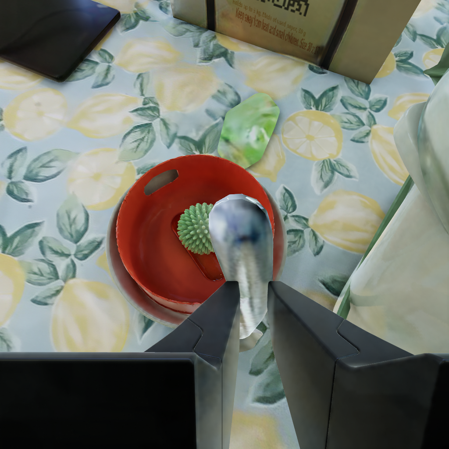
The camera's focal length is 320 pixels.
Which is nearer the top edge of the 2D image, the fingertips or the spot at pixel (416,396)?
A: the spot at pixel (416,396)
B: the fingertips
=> B: the fingertips
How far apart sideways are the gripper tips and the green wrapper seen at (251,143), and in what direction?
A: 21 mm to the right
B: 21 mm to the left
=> A: 21 mm to the right
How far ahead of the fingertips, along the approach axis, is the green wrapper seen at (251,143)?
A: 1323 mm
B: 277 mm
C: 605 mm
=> B: 277 mm
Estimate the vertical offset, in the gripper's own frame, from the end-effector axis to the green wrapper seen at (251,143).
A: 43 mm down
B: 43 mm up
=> B: 43 mm up
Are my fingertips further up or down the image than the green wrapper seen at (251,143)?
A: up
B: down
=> B: down
